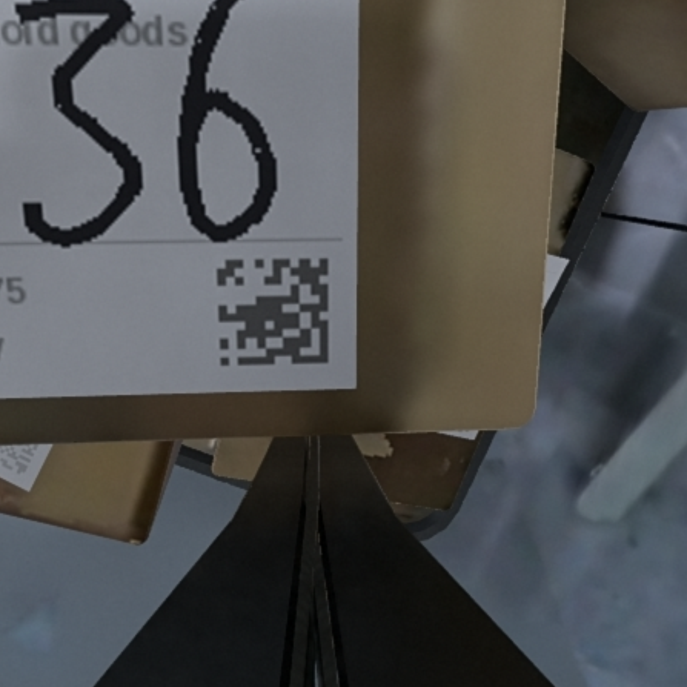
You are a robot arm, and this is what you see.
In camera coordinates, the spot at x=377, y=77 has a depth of 2.5 inches.
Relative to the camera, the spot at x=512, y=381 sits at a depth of 2.9 inches.
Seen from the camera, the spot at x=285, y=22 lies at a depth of 2.4 inches.
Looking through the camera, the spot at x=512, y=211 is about 2.7 inches away.
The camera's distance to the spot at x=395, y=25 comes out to 2.5 inches.
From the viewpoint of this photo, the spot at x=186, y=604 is 2.1 inches away.
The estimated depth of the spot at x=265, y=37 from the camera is 2.4 inches.
